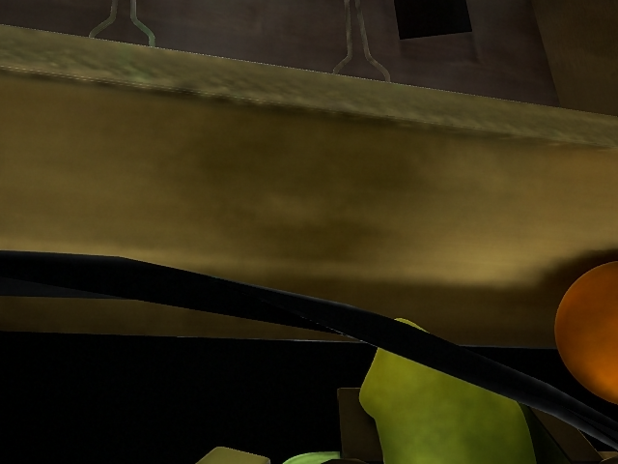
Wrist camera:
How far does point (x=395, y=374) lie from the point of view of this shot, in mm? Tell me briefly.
Its depth is about 145 millimeters.
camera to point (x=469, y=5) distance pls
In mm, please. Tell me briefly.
Its depth is about 419 millimeters.
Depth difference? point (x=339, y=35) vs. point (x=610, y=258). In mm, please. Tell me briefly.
by 160 millimeters
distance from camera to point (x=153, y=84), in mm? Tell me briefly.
Somewhere near 128 millimeters.
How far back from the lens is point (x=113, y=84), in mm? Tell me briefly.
Approximately 127 millimeters.
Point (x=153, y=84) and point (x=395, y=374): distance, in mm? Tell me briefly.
Around 73 millimeters, point to point.
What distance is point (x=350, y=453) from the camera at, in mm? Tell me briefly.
That's 128 millimeters.
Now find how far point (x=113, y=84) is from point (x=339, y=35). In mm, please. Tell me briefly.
Looks like 265 millimeters.
